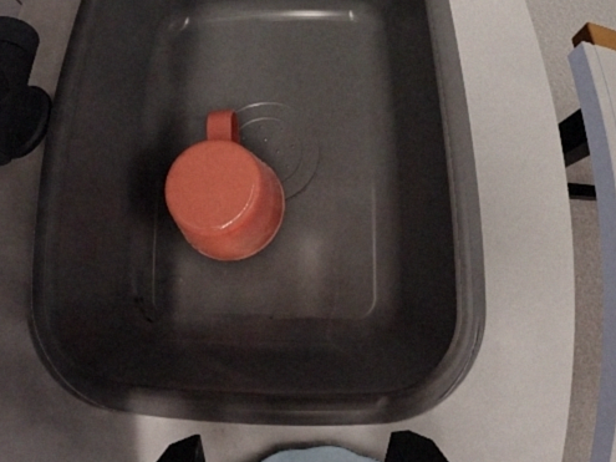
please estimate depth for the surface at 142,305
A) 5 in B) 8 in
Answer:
B)
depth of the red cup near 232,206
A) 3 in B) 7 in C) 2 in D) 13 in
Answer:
B)
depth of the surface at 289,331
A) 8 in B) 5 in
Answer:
A)
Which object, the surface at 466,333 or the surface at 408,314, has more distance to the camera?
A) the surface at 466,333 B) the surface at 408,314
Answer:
B)
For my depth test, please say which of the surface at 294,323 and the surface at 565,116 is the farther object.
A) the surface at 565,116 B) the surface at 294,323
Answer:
A)
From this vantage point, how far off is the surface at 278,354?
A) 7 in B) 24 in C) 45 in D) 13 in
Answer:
A)
